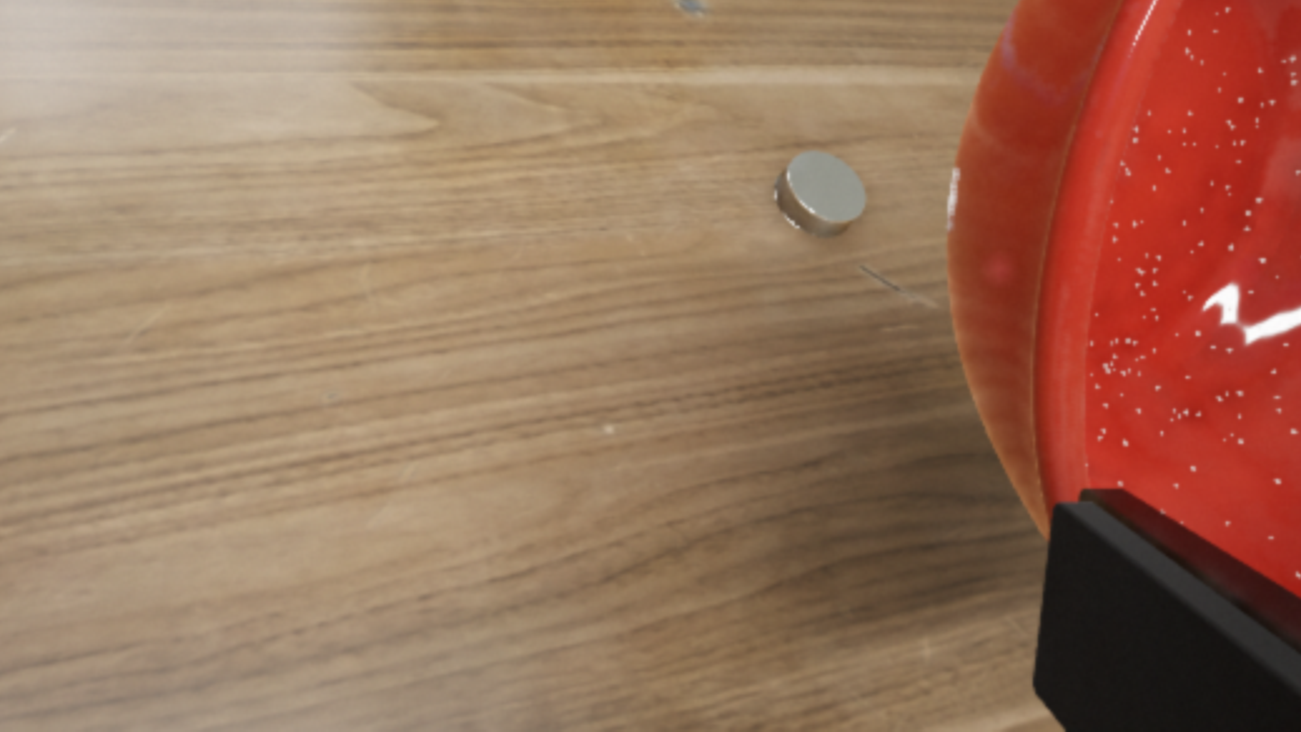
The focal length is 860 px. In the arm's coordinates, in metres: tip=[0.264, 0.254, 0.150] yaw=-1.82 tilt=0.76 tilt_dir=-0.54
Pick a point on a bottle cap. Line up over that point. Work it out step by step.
Bottle cap: at (810, 186)
Spot straight below the gripper: (364, 722)
Offset right in the image ≈ 0.165 m
Offset up in the image ≈ 0.207 m
Image right, in the arm's axes = (cos(yaw), sin(yaw)) = (cos(-1.82), sin(-1.82)) = (-0.247, -0.969)
Image up, in the arm's axes = (-sin(yaw), cos(yaw)) = (0.969, -0.247)
Move = offset right * image right + offset up * image up = 0.165 * (-0.247, -0.969) + 0.207 * (0.969, -0.247) = (0.160, -0.211) m
Goal = tip + move = (0.264, 0.254) + (0.160, -0.211) = (0.424, 0.043) m
Distance to move = sqrt(0.160^2 + (-0.211)^2) = 0.265 m
Lined up before the move (within 0.02 m)? 0.265 >= 0.02, so no
